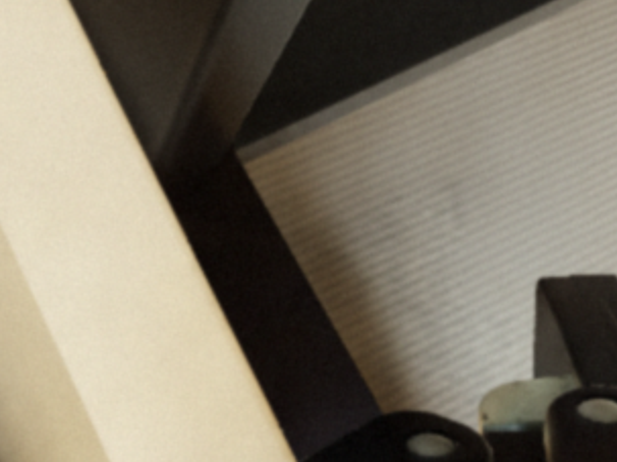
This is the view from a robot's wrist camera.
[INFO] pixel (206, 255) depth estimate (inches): 21.9
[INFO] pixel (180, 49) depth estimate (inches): 16.7
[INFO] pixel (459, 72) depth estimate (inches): 30.3
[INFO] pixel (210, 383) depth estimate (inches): 6.9
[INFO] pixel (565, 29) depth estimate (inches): 31.6
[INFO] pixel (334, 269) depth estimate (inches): 27.8
